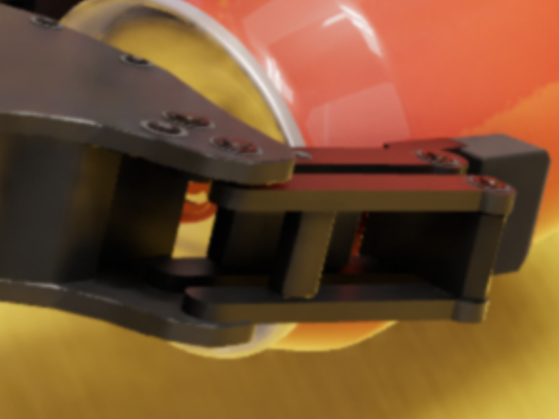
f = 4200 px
**Question:** Camera-to-pixel (440,385) range (inches)? No need to be exact.
**Answer:** 26

**Question:** Camera-to-pixel (204,102) range (inches)? No need to be exact.
**Answer:** 21

**Question:** Camera-to-pixel (520,314) range (inches)? No need to be exact.
**Answer:** 27

**Question:** Camera-to-pixel (442,348) range (inches)? No need to be exact.
**Answer:** 26

**Question:** Camera-to-pixel (231,416) range (inches)? No need to be exact.
**Answer:** 26

**Question:** Camera-to-pixel (374,136) range (inches)? No need to be exact.
**Answer:** 22

**Question:** What's the straight distance from pixel (520,314) over to pixel (204,102) (inches)? No need to be exact.
**Answer:** 6

**Question:** how far away is pixel (442,348) from pixel (67,151)
In inches, please. No need to be exact.
**Answer:** 6

